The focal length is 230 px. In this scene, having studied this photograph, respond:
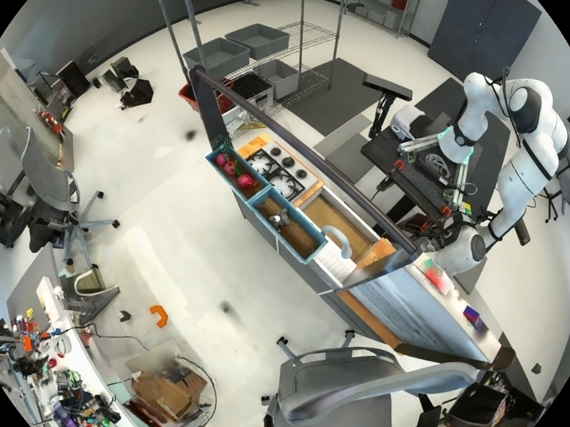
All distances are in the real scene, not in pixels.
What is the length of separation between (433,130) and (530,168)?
0.72 metres

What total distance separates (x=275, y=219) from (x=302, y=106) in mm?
1574

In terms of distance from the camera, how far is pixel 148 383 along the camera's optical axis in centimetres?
88.8

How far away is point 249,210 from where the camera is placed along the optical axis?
111.7 cm

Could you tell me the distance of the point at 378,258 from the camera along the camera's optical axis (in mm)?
820

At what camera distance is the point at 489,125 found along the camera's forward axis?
38.24 inches

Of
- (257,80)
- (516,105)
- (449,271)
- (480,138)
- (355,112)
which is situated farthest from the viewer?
(355,112)

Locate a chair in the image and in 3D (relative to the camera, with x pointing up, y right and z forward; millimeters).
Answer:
(351, 394), at (-306, 112, 289)

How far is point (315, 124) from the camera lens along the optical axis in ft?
5.98

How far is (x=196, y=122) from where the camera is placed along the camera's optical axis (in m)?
1.86

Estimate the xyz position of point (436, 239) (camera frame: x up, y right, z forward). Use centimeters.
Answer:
(-8.5, 48.8, 62.2)

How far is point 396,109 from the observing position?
1951 mm

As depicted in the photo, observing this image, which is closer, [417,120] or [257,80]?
[417,120]

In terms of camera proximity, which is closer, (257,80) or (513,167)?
(513,167)

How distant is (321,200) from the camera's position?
100.2cm

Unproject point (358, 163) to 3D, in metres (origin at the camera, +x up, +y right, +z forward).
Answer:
(0.371, 0.546, 1.619)

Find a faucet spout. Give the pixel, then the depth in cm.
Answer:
[336, 232], 63.3 cm

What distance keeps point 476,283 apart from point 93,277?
2.96m

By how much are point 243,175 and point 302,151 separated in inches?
16.25

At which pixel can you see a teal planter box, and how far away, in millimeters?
[264, 204], 763 millimeters
